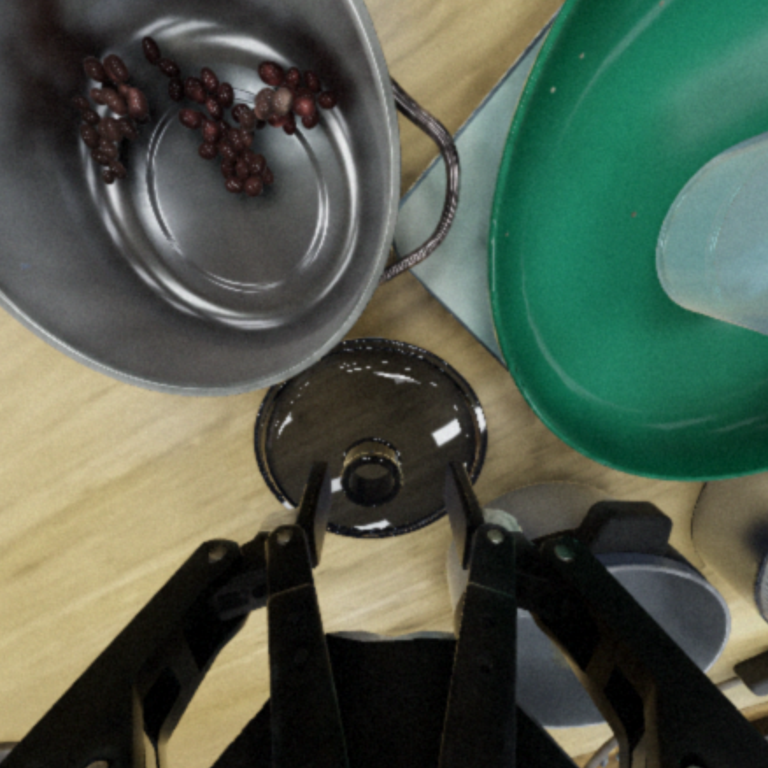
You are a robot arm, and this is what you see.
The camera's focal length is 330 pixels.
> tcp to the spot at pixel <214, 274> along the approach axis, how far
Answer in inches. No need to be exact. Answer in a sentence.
The forward offset of the spot at pixel <214, 274> from the gripper's fingertips along the gripper's pointing direction is 1 inch.
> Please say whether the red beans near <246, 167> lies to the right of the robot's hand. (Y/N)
N
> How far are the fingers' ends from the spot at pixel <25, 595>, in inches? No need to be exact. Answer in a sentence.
The gap from the gripper tips to the spot at pixel <25, 595> is around 10 inches.
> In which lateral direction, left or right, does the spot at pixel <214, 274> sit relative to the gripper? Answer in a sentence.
Compared with the jaws, the spot at pixel <214, 274> is off to the left.
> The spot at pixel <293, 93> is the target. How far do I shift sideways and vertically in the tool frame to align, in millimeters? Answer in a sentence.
To line the gripper up with the spot at pixel <293, 93> in its own frame, it should move 32 millimeters to the left and 143 millimeters up.
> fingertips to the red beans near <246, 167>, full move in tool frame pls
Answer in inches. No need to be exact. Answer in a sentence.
Using the gripper's own axes, the move from the fingertips to the red beans near <246, 167> is 2 inches to the left, 5 inches up and 1 inch forward.
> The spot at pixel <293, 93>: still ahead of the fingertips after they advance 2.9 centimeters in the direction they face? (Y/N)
N
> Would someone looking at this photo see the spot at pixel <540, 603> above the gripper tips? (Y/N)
N.
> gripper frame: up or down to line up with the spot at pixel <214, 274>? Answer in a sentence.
To aim directly at the spot at pixel <214, 274>, the end effector must shift, in its own frame, up.
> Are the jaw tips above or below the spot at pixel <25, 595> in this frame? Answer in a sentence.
In the frame, the jaw tips are above the spot at pixel <25, 595>.
